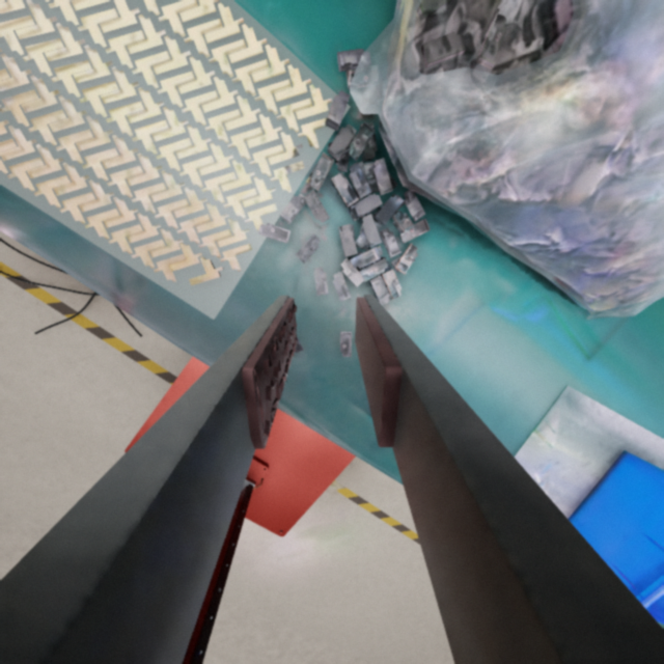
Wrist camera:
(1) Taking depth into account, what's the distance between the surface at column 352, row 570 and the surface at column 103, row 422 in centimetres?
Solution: 130.9 cm
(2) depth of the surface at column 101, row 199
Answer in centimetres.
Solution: 16.6 cm
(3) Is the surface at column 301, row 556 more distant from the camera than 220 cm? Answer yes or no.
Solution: no
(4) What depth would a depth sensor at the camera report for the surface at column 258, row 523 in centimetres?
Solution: 79.7 cm
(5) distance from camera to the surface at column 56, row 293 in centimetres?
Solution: 84.2 cm
